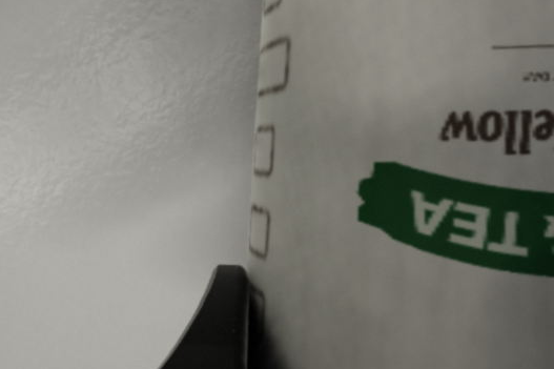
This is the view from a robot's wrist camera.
Q: In the wrist-mounted camera's frame, is an up or a down shift needed to point at the surface at (128, 306)?
A: down
Q: can u tell if the surface at (28, 108) is left or right of gripper
A: left
Q: distance left right from fingers to the surface at (12, 290)?
A: left: 4.0 inches
Q: Does reaching the surface at (128, 306) mean moving the hand left or right?
A: left
Q: Is the surface at (12, 290) still farther away than 4 inches along the line the tool tip is pointing? Return a boolean.
A: false
